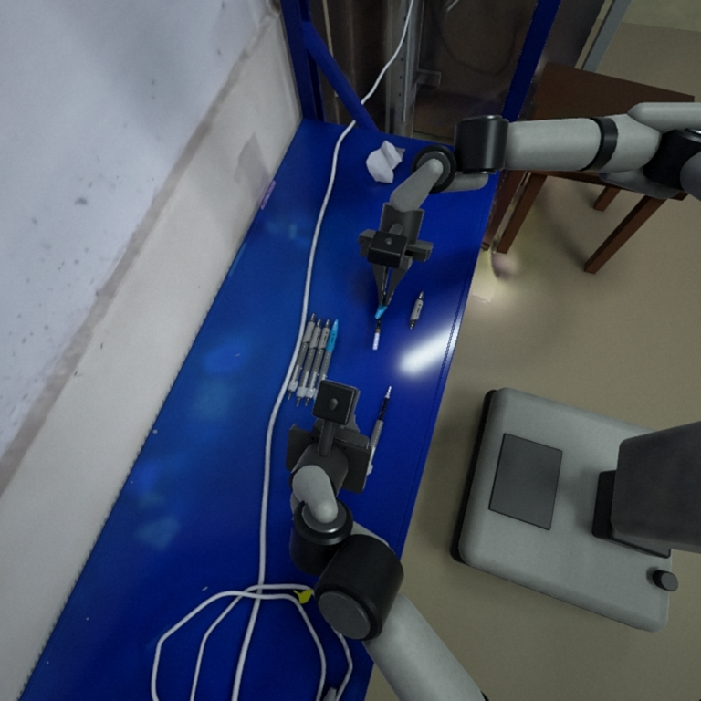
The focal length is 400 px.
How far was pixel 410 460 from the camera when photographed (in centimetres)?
55.7

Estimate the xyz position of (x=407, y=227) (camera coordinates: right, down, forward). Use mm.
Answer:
(77, -167, 540)

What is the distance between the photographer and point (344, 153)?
0.762 metres

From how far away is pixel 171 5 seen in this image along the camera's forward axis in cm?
45.4

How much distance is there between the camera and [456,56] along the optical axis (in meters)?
1.280

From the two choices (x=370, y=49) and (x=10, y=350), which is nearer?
(x=10, y=350)

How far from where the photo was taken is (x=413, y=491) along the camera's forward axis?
0.543m

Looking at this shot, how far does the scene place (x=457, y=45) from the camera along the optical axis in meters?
1.250

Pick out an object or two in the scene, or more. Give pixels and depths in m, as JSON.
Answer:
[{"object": "white tissue paper", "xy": [375, 164], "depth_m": 0.706}, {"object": "long white cable", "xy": [312, 253], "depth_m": 0.681}]

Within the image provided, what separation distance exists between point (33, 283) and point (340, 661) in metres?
0.541

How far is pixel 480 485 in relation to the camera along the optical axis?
1.020 meters

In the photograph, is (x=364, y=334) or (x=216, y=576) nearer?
(x=216, y=576)

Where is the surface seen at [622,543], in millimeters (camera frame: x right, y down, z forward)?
(598, 425, 876)

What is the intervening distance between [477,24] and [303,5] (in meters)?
0.804

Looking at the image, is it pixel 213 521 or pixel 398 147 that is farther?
pixel 398 147

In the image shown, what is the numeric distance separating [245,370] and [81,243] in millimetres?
273

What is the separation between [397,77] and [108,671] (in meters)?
1.684

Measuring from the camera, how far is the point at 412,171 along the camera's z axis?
512 mm
